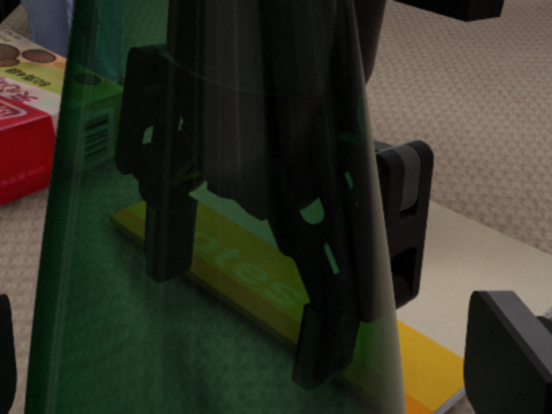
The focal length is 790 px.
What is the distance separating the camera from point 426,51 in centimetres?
69.8

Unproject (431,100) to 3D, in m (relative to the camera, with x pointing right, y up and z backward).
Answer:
(0.120, 0.082, -0.607)

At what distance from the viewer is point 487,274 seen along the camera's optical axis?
40.2 cm

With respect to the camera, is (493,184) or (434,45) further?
(434,45)

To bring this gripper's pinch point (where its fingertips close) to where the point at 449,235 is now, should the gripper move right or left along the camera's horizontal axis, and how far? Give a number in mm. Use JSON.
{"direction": "right", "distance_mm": 101}

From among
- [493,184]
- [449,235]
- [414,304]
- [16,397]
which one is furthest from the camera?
[493,184]

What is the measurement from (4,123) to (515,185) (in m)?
0.313

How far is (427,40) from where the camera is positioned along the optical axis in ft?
2.363

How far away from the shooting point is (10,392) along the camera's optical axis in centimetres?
14.4

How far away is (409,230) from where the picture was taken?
10.29 inches

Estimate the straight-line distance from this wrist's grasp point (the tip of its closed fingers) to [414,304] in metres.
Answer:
0.241

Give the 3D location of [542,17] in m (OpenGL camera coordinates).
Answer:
(0.266, 0.189, -0.788)

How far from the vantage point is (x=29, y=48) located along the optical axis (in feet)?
1.784

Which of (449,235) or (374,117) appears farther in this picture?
(374,117)

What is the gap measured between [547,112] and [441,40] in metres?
0.159

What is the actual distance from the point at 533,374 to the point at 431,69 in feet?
1.871

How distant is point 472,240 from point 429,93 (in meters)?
0.220

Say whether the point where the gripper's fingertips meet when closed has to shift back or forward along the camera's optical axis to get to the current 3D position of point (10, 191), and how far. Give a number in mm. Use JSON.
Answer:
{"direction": "forward", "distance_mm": 303}

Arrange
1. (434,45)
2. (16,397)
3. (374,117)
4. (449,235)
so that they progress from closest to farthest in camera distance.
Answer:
(16,397) → (449,235) → (374,117) → (434,45)

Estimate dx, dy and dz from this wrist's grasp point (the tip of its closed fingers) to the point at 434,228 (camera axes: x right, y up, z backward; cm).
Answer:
(9.4, 1.1, -28.4)

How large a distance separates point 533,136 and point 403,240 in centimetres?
33.7

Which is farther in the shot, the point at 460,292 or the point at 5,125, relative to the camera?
the point at 5,125

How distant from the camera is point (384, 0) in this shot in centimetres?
26.3

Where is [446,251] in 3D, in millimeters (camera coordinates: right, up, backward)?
(91, -24, -419)

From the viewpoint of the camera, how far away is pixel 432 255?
16.35 inches

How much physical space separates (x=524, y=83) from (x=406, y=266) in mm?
420

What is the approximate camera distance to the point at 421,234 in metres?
0.268
